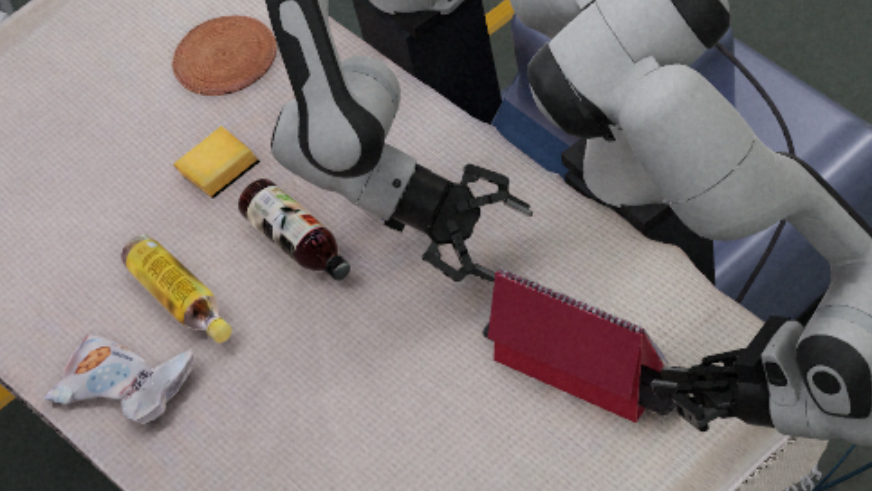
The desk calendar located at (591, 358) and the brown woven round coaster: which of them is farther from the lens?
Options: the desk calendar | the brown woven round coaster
the brown woven round coaster
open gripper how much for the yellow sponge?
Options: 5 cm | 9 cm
9 cm
